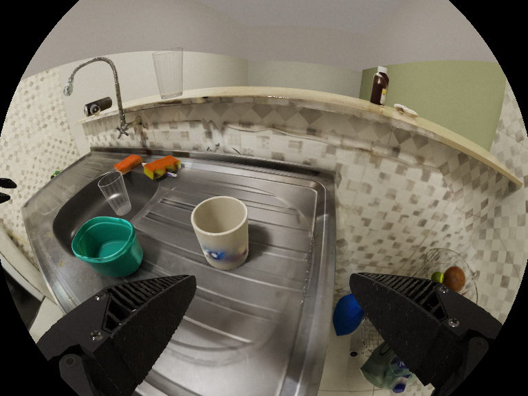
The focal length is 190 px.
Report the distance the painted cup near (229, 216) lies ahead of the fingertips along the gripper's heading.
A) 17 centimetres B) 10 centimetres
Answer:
A
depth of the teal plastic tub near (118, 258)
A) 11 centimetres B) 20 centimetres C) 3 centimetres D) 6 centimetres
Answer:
B
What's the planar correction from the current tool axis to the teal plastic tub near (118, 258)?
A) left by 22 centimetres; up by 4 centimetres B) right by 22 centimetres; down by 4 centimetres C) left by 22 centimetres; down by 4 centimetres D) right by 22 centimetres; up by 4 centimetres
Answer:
C
